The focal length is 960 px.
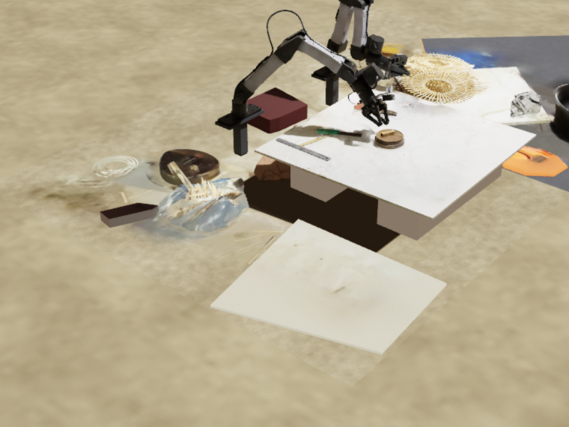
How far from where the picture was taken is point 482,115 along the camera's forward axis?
4318mm

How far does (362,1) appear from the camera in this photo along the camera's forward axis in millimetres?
4052

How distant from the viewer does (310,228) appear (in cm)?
353.6

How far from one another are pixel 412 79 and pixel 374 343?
1497mm

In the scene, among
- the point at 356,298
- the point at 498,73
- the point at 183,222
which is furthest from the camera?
the point at 498,73

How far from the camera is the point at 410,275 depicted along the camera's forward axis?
10.778 ft

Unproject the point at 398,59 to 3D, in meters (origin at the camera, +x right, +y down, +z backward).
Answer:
(0.492, -0.664, -4.134)

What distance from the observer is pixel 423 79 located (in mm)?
4098

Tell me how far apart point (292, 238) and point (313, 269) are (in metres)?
0.205

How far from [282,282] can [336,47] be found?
139.8 centimetres

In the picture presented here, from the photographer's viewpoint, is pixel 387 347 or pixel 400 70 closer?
pixel 387 347

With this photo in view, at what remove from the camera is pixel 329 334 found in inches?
118.88

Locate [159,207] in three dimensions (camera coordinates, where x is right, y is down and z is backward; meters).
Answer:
(-0.474, -0.021, -3.664)

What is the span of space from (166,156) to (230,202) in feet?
1.425

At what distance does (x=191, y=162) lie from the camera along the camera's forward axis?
153.21 inches

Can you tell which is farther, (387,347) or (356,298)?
(356,298)

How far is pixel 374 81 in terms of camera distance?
3714mm
